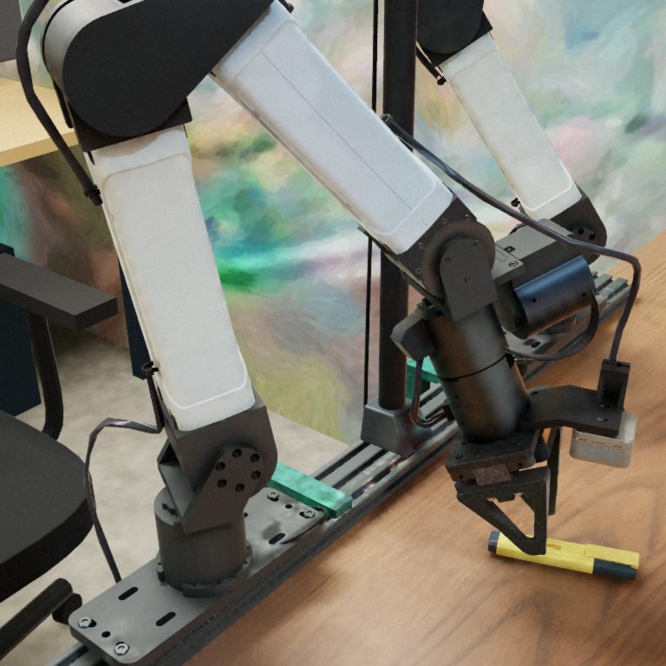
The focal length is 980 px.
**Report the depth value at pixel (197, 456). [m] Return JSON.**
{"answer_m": 0.635}

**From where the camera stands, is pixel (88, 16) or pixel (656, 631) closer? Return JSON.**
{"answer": "pixel (88, 16)"}

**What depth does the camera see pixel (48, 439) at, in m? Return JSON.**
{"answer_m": 1.419}

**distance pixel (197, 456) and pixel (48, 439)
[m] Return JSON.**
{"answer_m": 0.852}

